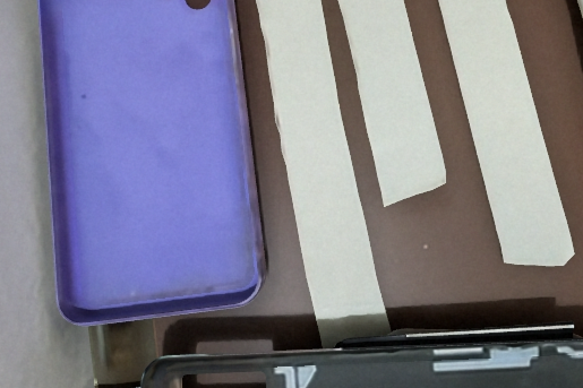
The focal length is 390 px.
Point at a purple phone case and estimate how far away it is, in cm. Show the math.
Location: (133, 121)
Edges: (45, 122), (245, 98)
Apparent span = √((245 − 45)² + (122 − 98)²) = 201 px
Physical span ≈ 7.9 cm
Depth = focal length × physical span / apparent span = 390 × 7.9 / 201 = 15.3 cm
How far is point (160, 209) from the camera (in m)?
0.154
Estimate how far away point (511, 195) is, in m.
0.148
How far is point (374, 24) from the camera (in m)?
0.157
